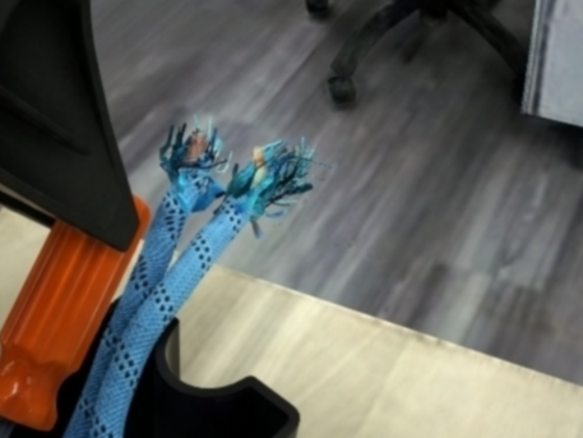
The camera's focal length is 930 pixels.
Question: Need the farther of the spot at (x=403, y=72) and the orange screwdriver at (x=50, y=326) from the camera.
Answer: The spot at (x=403, y=72).

Question: Need the farther of the blue rope at (x=169, y=294) and the spot at (x=564, y=275) from the camera.
Answer: The spot at (x=564, y=275).

Question: Need the farther of the spot at (x=65, y=396) and the spot at (x=479, y=125) from the camera.
Answer: The spot at (x=479, y=125).

